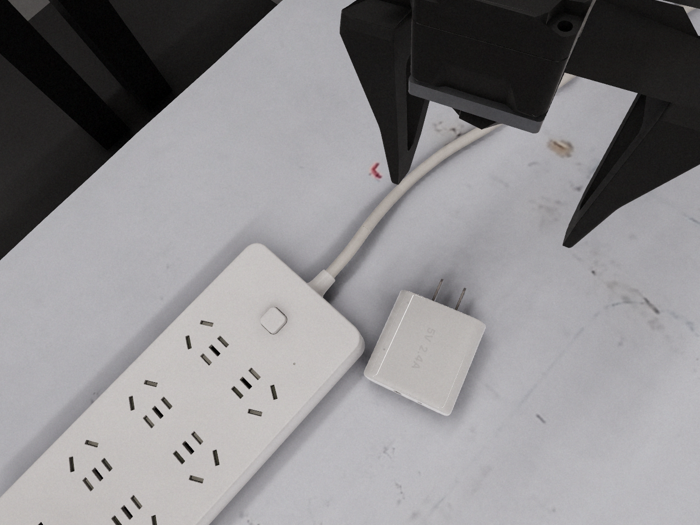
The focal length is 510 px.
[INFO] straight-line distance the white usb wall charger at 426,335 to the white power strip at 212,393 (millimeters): 115
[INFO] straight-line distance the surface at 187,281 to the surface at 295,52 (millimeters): 178
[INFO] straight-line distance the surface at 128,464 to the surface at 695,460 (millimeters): 284
